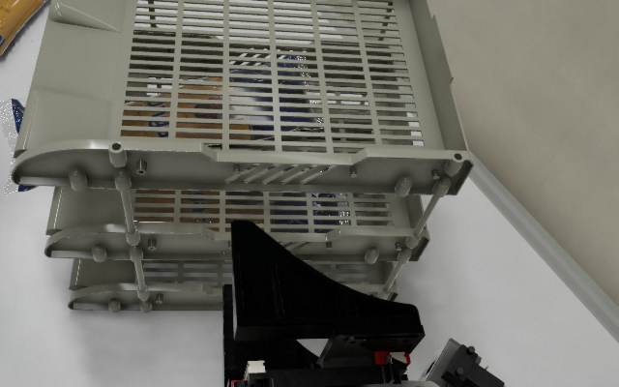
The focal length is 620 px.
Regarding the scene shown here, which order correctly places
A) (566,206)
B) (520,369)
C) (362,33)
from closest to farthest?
(362,33), (520,369), (566,206)

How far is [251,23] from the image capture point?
34.49 inches

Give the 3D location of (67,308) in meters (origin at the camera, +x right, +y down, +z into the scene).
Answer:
(-0.237, 0.112, 0.607)

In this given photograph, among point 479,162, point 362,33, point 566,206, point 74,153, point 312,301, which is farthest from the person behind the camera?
point 479,162

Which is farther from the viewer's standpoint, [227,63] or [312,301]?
[227,63]

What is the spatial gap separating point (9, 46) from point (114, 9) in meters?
0.332

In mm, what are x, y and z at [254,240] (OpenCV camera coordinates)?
(-33, 28, 370)

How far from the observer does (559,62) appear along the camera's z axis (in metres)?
0.641

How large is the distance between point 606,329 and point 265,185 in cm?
45.9

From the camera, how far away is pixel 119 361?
58.5cm

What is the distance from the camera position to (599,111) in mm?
625

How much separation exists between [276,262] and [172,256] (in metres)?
0.197

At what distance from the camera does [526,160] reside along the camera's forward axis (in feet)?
2.414

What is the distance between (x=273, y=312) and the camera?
343 mm

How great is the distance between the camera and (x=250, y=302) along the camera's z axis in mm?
344

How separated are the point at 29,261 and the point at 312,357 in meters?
0.353

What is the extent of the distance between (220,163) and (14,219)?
1.099 ft

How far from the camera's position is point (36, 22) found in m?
0.819

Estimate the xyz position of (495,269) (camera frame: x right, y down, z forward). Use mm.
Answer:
(210, 86, 700)

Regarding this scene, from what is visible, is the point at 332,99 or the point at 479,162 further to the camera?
the point at 479,162

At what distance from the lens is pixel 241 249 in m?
0.365

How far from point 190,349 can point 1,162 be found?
0.308 m

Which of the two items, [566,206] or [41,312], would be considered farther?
[566,206]
